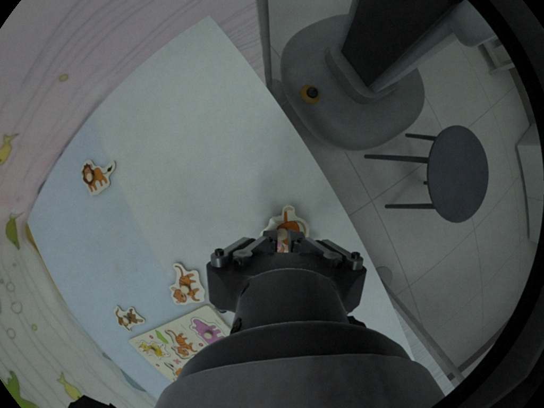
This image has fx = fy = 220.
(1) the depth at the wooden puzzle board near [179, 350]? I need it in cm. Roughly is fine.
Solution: 30 centimeters from the camera.
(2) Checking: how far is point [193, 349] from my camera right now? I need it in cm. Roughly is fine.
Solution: 30 centimeters, roughly.
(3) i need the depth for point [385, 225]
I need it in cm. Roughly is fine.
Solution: The depth is 102 centimeters.
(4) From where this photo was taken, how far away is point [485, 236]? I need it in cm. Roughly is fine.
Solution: Estimated at 102 centimeters.
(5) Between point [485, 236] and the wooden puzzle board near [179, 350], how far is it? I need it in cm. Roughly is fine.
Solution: About 179 centimeters.
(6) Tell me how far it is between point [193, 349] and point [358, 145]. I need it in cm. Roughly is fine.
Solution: They're about 76 centimeters apart.
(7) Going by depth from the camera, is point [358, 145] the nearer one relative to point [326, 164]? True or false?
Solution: true
